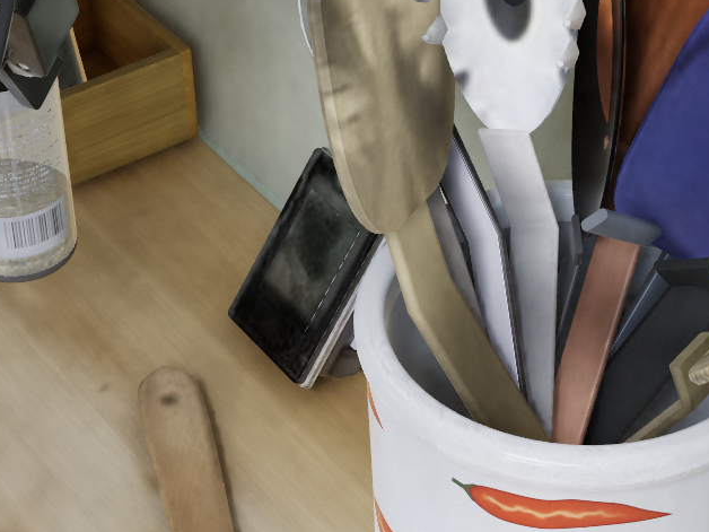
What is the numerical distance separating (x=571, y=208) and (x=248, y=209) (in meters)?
0.318

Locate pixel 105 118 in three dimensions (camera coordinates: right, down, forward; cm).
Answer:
(-12.2, -7.2, 103.8)

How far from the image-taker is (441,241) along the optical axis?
28.10 inches

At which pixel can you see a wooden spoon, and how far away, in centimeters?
[197, 469], 87.5 centimeters

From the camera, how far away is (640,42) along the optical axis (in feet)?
2.275

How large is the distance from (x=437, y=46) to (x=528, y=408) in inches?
5.11

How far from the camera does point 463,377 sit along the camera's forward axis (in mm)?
701

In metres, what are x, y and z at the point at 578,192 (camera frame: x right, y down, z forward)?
(0.076, -0.025, 0.729)

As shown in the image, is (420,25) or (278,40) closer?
(420,25)

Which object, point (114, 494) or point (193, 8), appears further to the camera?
point (193, 8)

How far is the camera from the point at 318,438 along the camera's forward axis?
902 mm

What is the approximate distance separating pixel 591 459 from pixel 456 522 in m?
0.058

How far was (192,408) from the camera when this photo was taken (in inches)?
35.62

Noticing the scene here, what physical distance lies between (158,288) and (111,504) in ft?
0.461

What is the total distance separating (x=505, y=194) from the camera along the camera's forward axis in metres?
0.716

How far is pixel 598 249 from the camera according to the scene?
73.0 cm

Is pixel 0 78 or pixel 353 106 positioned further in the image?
pixel 0 78

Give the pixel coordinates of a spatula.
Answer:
(408, 105)

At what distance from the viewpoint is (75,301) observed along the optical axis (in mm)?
979
